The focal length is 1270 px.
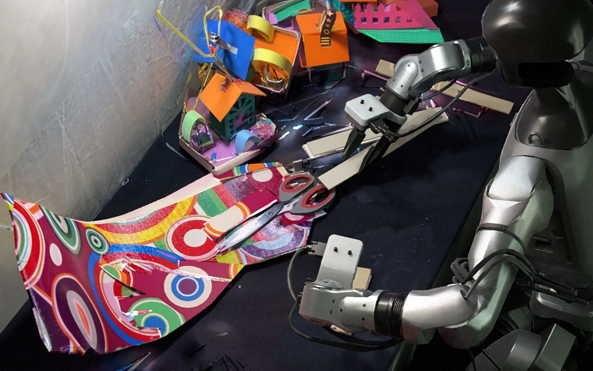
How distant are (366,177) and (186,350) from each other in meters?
0.440

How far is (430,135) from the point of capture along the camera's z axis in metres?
2.161

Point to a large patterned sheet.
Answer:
(104, 286)

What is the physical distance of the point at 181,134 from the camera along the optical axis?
2.093m

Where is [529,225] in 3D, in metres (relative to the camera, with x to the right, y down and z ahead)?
(0.298, 0.052, 1.623)

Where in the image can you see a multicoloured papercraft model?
(238, 127)

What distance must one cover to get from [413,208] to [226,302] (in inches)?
13.83

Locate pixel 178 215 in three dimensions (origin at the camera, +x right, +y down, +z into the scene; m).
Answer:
(-0.188, 0.048, 2.020)

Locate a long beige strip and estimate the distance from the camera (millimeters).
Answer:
(330, 144), 2136 millimeters

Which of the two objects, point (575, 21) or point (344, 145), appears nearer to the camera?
point (575, 21)

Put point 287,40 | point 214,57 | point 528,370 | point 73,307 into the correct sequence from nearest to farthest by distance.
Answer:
point 73,307 < point 528,370 < point 214,57 < point 287,40

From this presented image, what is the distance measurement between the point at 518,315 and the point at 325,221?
1.612 ft

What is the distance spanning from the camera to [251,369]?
1.862 meters

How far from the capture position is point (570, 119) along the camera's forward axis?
1.664 m

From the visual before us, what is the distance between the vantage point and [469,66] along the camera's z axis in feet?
6.462

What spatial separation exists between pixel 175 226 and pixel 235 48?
0.320 meters

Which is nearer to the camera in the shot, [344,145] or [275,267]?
[275,267]

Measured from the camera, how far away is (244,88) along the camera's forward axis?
2.092 m

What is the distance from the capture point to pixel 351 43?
2.309m

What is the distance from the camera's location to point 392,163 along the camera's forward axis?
2121 millimetres
